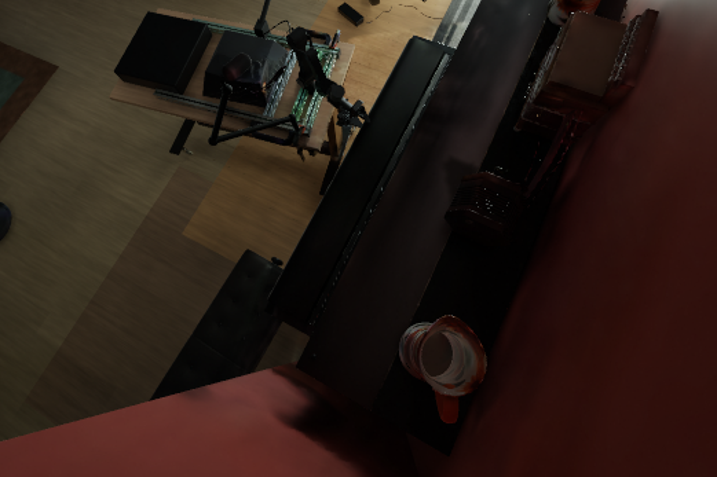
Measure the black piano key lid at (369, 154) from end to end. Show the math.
Physical span ~ 135.8 cm
Opposite edges: (287, 310), (428, 44)
Apparent span = sqrt((428 - 287)**2 + (310 - 44)**2) = 301 px
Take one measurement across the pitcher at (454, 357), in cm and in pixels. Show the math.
Physical span ~ 12.2 cm
Opposite edges: (423, 380), (479, 341)
Apparent span = sqrt((479 - 423)**2 + (380 - 341)**2) = 68 px
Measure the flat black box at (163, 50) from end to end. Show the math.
Physical span ~ 41.3 cm
Opposite edges: (145, 87), (180, 18)
Apparent span = sqrt((180 - 145)**2 + (87 - 18)**2) = 77 px
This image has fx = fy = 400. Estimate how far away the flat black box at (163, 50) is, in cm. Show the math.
Depth = focal length * physical span / apparent span = 400 * 41.3 / 77 = 214.5 cm
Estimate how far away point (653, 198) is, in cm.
58.5
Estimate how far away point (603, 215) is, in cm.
73.1
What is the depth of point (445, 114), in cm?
121.9
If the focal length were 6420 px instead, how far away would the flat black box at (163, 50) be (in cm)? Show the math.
Depth = focal length * physical span / apparent span = 6420 * 41.3 / 77 = 3443.5 cm
